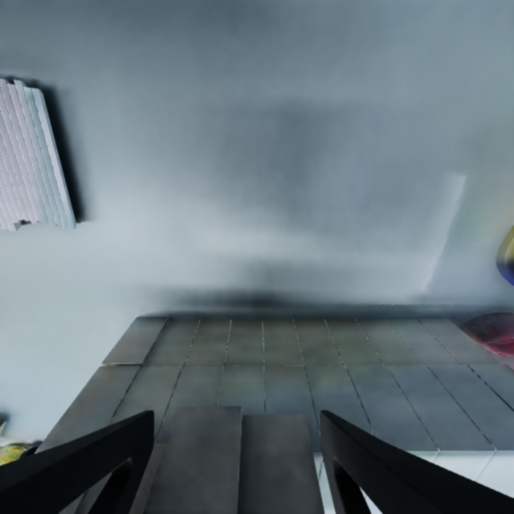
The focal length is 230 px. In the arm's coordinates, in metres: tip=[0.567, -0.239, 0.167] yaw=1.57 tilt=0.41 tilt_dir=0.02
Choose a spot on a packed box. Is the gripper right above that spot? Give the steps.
Packed box: pixel (422, 395)
Where the gripper would land: (247, 280)
Gap right in the image ≈ 0.110 m
Gap up in the image ≈ -0.041 m
Image right, in the arm's axes = (cos(yaw), sin(yaw)) = (cos(1.57), sin(1.57)) = (0.001, 1.000)
Image up, in the arm's axes = (-sin(yaw), cos(yaw)) = (-1.000, 0.001)
Move = gap right × image right + gap up × image up = 0.110 × (0.001, 1.000) + (-0.041) × (-1.000, 0.001) = (0.041, 0.110) m
Target = tip + move = (0.567, -0.239) + (0.041, 0.110) = (0.608, -0.129) m
Distance to move = √(0.041² + 0.110²) = 0.117 m
Lined up (within 0.02 m)? 0.117 ≥ 0.02, so no
